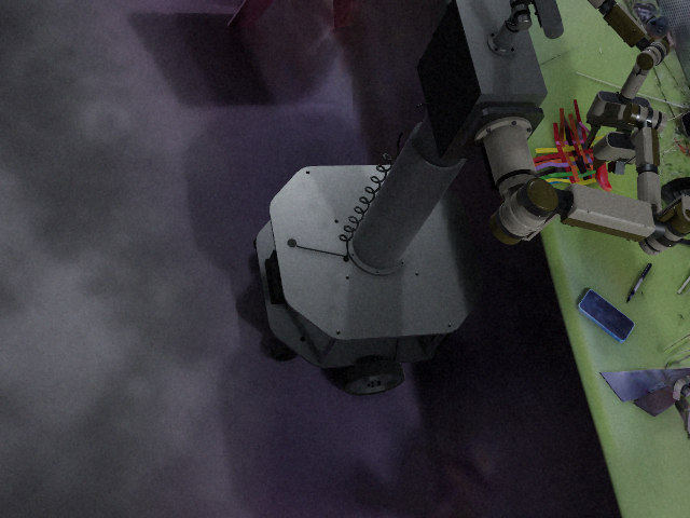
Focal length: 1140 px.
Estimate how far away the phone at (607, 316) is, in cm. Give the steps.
True size ~ 15.4 cm
Edge pixels: (582, 297), (629, 334)
Apparent size = sqrt((629 - 582)**2 + (334 - 297)**2) = 60 px
Distance from the camera = focal length * true size / apparent size = 1140 * 15.4 / 60 = 292.6 cm
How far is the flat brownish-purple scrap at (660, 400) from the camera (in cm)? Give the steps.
True size ~ 9.0 cm
Edge pixels: (642, 410), (672, 395)
Apparent size = sqrt((672 - 642)**2 + (410 - 395)**2) = 34 px
Distance from the camera = focal length * true size / apparent size = 1140 * 9.0 / 34 = 301.8 cm
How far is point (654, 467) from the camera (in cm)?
283.5
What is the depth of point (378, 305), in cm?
331.5
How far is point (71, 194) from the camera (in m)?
3.621
